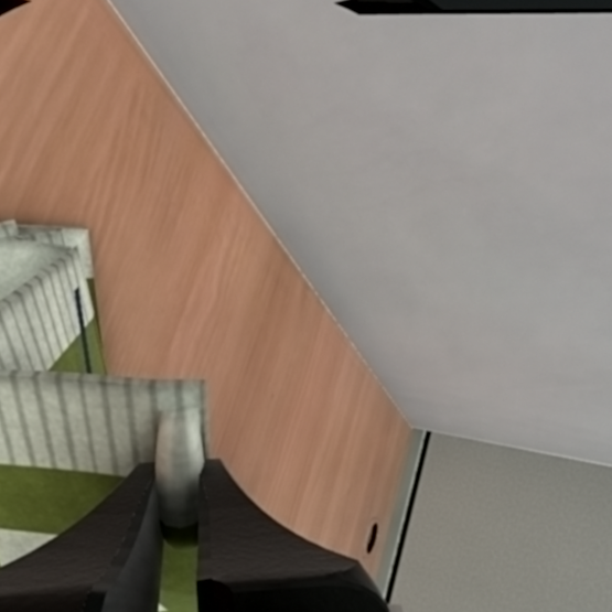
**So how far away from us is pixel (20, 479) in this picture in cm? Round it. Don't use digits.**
eleven centimetres

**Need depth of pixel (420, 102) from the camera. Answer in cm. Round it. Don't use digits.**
twenty-five centimetres

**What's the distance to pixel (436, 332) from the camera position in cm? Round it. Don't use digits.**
forty-six centimetres

